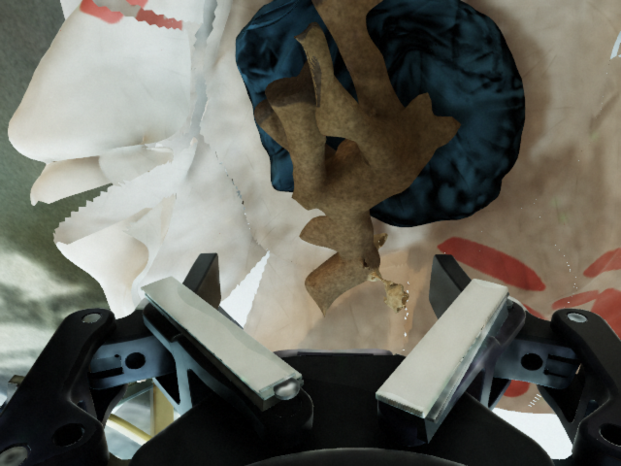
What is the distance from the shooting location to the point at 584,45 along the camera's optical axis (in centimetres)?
28.5

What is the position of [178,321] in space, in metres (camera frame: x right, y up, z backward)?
(-0.033, -0.022, -0.111)

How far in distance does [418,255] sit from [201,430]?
1.119 feet

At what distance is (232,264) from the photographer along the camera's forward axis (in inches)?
16.97

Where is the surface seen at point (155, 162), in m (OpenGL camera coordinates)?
(-0.098, 0.045, -0.281)

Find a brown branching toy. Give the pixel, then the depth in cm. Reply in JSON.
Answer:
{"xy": [375, 150], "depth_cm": 27.9}

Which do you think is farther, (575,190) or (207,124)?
(207,124)

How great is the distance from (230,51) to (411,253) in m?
0.236

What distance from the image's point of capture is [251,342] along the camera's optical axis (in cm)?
10.2

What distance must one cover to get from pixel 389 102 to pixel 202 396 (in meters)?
0.233

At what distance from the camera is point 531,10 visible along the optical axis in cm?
28.3

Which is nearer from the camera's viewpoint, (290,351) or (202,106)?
(290,351)

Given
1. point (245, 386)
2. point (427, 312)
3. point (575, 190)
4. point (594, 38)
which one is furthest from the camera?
point (427, 312)

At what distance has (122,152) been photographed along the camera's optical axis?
26.7 cm

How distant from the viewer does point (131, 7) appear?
0.908ft

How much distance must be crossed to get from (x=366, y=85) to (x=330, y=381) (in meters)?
0.226

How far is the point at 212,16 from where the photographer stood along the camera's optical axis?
337mm

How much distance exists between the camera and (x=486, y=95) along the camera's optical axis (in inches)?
11.35
